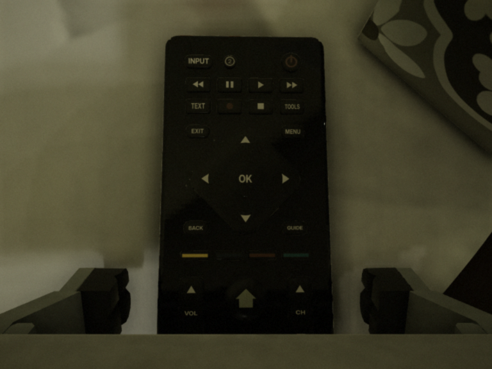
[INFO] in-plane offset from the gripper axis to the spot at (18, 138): left by 9.0 centimeters / up by 4.3 centimeters
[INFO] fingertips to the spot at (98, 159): 7.6 centimeters
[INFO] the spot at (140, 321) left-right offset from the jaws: left by 3.9 centimeters
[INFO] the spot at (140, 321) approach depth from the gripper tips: 0.9 centimeters
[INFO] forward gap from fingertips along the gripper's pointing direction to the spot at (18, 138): 3.7 centimeters
